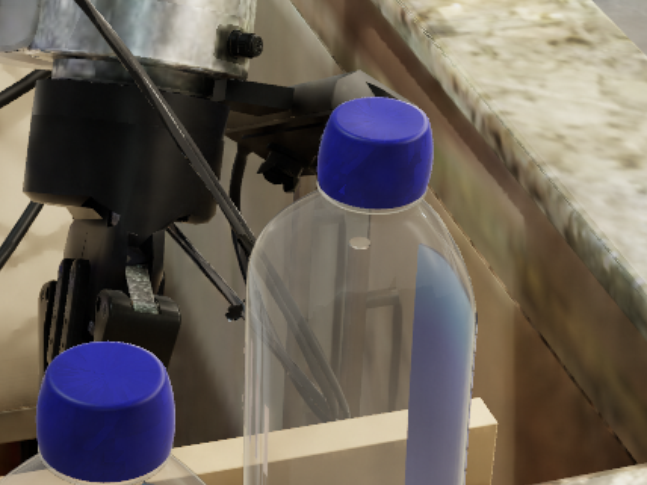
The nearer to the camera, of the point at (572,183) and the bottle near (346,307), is the bottle near (346,307).
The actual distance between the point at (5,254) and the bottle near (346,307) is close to 38.7 cm.
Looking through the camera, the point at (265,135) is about 96.5 cm away.
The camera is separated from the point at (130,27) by 87.9 cm.
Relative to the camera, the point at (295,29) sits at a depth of 137.4 cm.
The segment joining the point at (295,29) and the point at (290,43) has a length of 1.4 cm.
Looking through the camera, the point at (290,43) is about 138.5 cm away.
